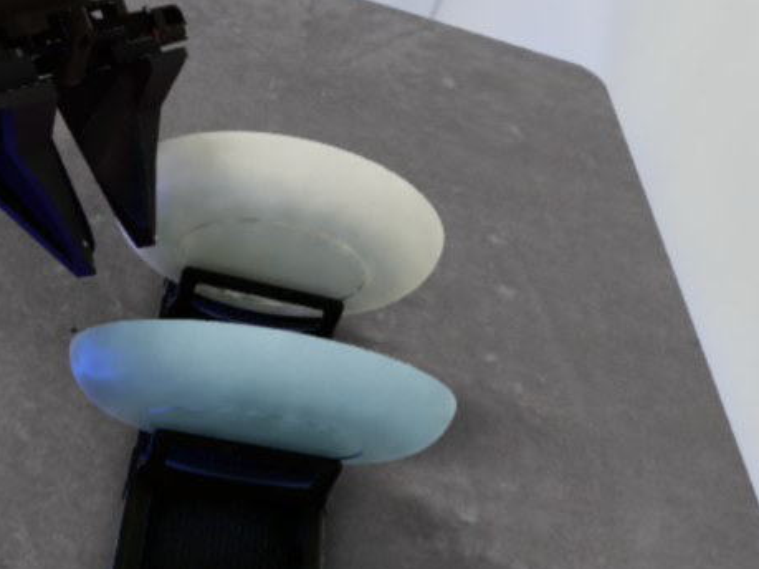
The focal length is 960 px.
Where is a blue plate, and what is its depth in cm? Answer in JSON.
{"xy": [351, 384], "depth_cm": 41.9}
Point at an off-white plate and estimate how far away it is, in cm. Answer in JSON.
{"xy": [262, 194], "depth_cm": 49.7}
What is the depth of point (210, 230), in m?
0.53
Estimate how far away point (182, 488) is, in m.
0.55
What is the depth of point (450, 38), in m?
1.04
